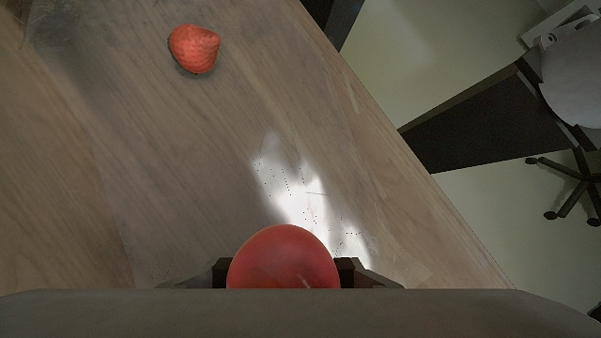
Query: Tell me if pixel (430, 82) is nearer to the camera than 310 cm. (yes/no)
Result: Yes.
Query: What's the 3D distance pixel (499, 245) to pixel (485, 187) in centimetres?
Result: 36
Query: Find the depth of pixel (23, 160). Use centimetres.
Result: 18
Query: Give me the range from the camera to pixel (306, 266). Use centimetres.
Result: 9
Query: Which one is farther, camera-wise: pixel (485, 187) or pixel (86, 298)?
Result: pixel (485, 187)
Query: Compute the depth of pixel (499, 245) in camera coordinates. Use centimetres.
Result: 125
